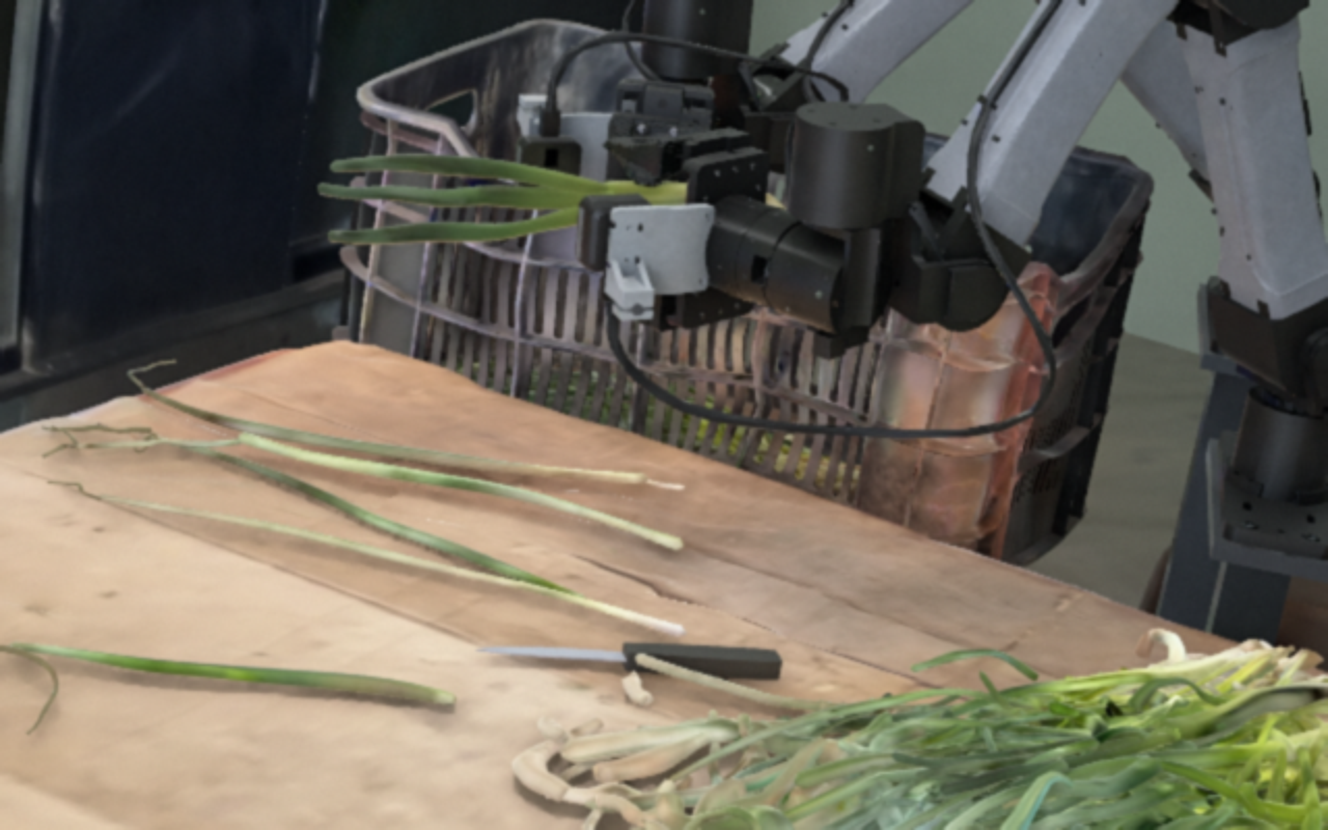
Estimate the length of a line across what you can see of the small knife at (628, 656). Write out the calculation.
Actual size ~ 16.9 cm
Opposite edges: (483, 648), (781, 665)
Size in pixels = sqrt((781 - 483)**2 + (665 - 648)**2) = 298 px
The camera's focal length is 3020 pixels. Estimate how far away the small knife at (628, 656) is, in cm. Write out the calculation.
Depth = focal length * actual size / size in pixels = 3020 * 16.9 / 298 = 171.3 cm
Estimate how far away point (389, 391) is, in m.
2.071
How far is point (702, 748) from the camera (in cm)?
160.1
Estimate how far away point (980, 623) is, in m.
1.838
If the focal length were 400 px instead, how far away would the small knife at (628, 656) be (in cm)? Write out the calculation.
Depth = focal length * actual size / size in pixels = 400 * 16.9 / 298 = 22.7 cm
